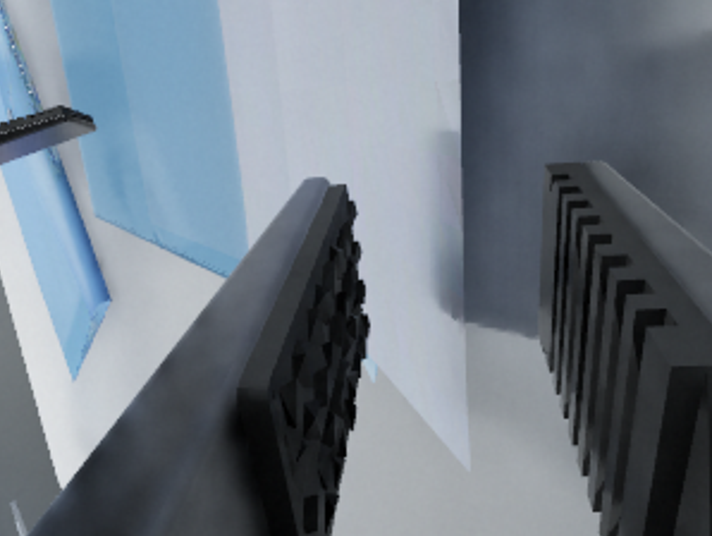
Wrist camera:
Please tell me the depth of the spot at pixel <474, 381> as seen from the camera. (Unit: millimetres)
118
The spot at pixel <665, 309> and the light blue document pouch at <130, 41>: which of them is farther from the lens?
light blue document pouch at <130, 41>
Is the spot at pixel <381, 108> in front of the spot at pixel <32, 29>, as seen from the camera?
yes
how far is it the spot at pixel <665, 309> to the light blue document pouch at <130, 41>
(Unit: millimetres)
226
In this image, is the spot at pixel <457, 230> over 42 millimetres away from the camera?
yes
